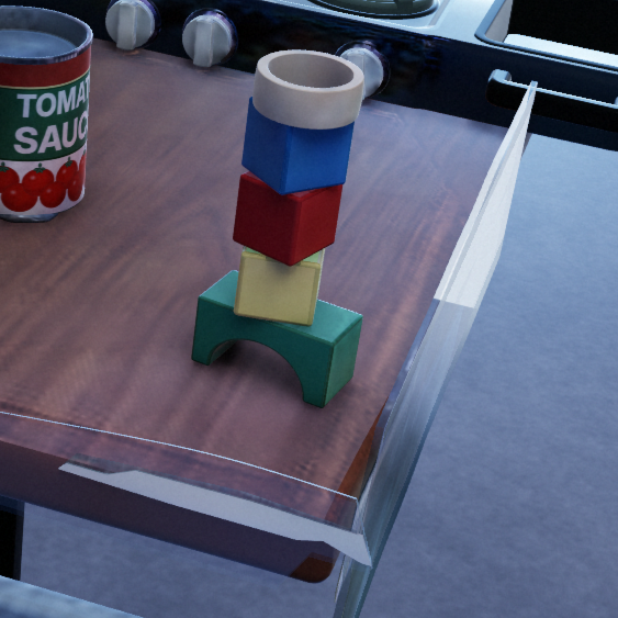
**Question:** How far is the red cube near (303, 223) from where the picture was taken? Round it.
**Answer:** 61 cm

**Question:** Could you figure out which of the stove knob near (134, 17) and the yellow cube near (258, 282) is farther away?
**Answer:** The stove knob

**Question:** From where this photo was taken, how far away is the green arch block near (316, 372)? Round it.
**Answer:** 64 cm

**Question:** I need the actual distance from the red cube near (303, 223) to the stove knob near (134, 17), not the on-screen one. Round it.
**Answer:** 37 cm

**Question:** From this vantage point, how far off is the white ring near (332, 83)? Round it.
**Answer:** 61 cm

